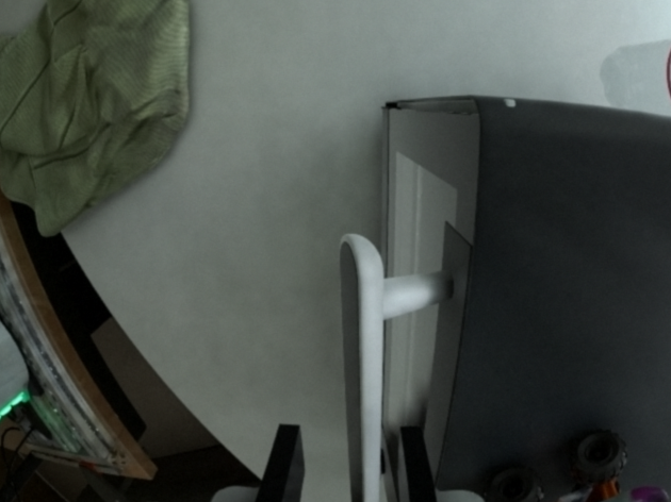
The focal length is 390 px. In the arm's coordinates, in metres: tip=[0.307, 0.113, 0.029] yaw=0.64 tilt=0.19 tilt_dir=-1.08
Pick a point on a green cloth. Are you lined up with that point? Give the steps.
Green cloth: pixel (48, 120)
Spot straight below the gripper: (355, 404)
Gap right in the picture ≈ -0.309 m
Gap up in the picture ≈ 0.111 m
Picture right, in the arm's axes = (cos(yaw), sin(yaw)) = (cos(0.64), sin(0.64)) = (0.802, 0.597)
Picture up, in the arm's axes = (-sin(yaw), cos(yaw)) = (-0.597, 0.802)
Move = gap right × picture right + gap up × picture up = -0.309 × (0.802, 0.597) + 0.111 × (-0.597, 0.802) = (-0.314, -0.095) m
Goal = tip + move = (0.307, 0.113) + (-0.314, -0.095) = (-0.007, 0.018) m
Distance to move = √((-0.314)² + (-0.095)²) = 0.328 m
Lined up (within 0.02 m)? 0.328 ≥ 0.02, so no
